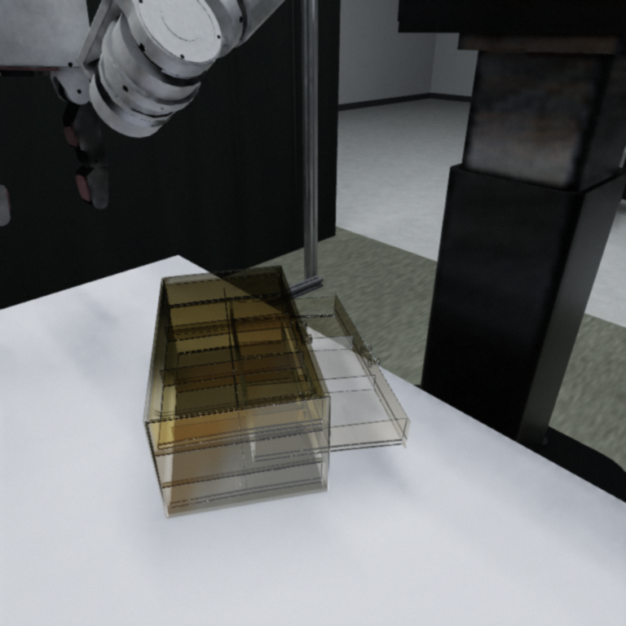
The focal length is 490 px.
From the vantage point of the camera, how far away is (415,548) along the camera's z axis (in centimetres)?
36.0

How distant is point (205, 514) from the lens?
0.386 meters

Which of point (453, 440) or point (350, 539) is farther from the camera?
point (453, 440)

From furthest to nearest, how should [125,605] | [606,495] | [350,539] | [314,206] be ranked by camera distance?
[314,206] → [606,495] → [350,539] → [125,605]

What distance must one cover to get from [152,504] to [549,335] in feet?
1.415

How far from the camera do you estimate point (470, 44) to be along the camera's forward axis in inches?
18.01

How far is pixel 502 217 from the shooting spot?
19.61 inches

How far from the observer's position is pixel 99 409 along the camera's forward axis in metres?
0.493

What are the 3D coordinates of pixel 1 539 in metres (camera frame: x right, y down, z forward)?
(-0.234, 0.170, 0.367)

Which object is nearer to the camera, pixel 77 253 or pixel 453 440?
pixel 453 440

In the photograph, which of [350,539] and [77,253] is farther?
[77,253]

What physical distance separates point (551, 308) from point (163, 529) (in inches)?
16.53

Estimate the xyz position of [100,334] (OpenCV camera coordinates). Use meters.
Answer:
(-0.267, 0.027, 0.615)

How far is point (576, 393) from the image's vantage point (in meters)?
1.410

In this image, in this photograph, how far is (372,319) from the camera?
5.809 feet

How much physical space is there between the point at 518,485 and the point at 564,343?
246mm

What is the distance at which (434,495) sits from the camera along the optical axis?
1.316 feet

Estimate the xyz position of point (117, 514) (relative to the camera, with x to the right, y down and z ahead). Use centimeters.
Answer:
(-15.4, 15.9, 38.6)

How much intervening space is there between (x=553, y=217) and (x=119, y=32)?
17.19 inches

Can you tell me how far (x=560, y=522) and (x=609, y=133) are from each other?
1.144ft

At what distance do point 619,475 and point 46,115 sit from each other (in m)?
1.621

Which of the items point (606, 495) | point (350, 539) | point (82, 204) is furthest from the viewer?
point (82, 204)

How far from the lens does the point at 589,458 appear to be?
0.857 meters
